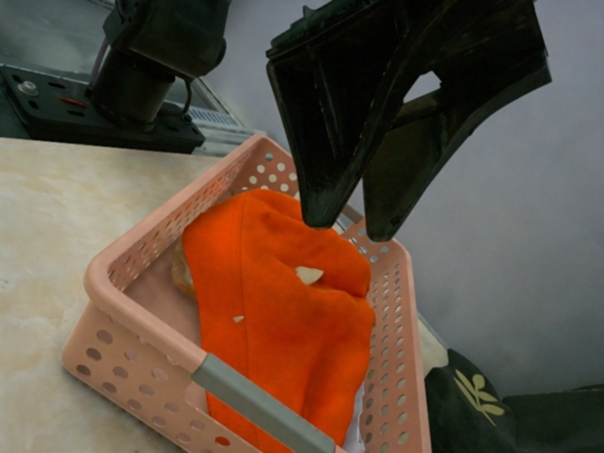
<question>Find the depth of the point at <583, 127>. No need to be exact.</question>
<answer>From where the picture was taken, the point at <583, 127> is about 48 centimetres away.</answer>
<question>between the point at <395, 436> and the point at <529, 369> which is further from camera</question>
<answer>Between the point at <395, 436> and the point at <529, 369>, the object deeper in the scene is the point at <529, 369>.</answer>
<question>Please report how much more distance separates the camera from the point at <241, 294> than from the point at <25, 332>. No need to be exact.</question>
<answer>Depth-wise, the point at <241, 294> exceeds the point at <25, 332> by 6 centimetres.</answer>
